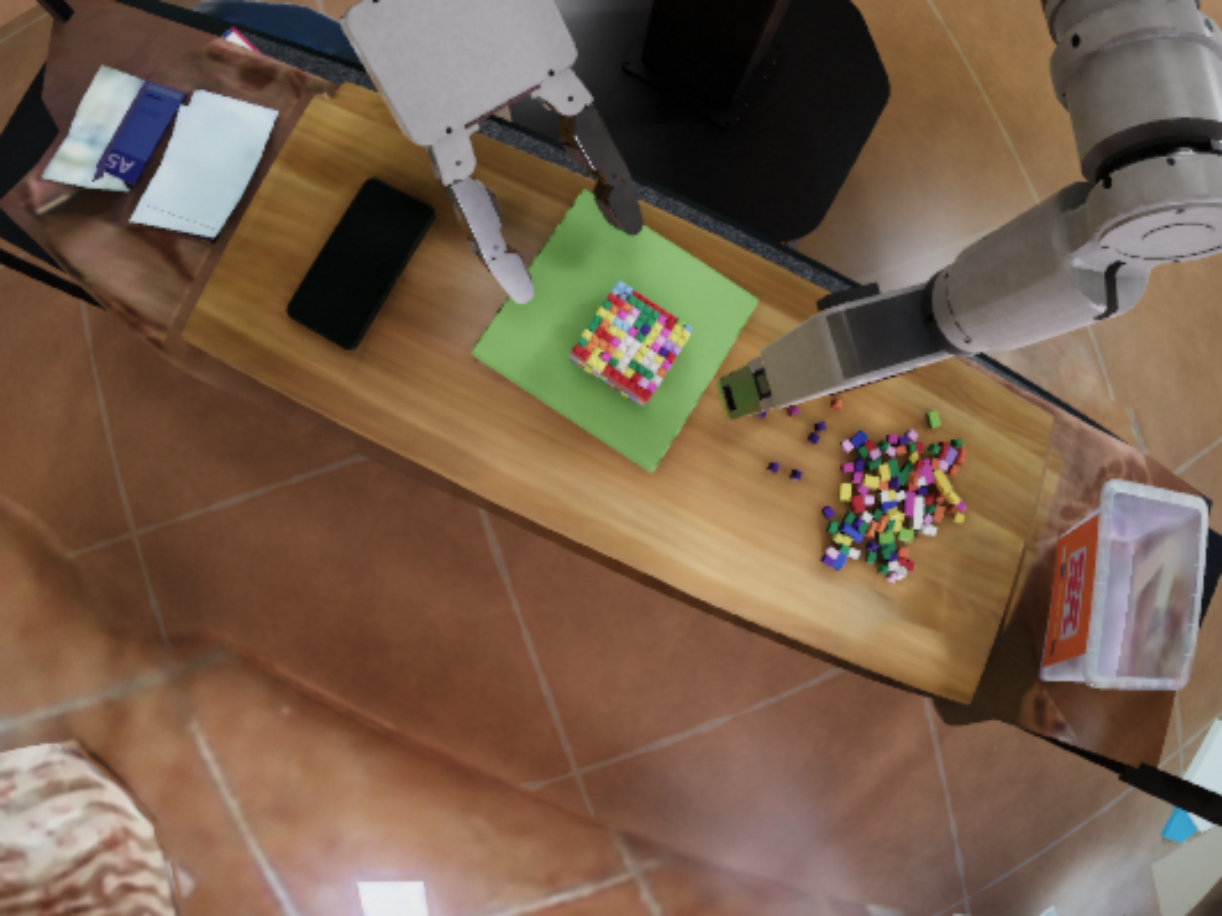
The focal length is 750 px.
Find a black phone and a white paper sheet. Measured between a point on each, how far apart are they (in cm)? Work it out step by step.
Black phone: pixel (339, 316), depth ~ 70.6 cm
White paper sheet: pixel (201, 185), depth ~ 75.2 cm
Difference in the image plane ~ 22.9 cm
Depth difference = 75.2 - 70.6 = 4.6 cm
Total distance = sqrt(difference in the image plane**2 + depth difference**2) = sqrt(22.9**2 + 4.6**2) = 23.4 cm
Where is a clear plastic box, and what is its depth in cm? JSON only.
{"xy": [1128, 571], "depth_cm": 64.6}
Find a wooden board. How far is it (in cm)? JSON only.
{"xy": [406, 355], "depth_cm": 70.7}
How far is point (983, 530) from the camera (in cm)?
65.3
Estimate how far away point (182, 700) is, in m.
1.124
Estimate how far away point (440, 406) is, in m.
0.698
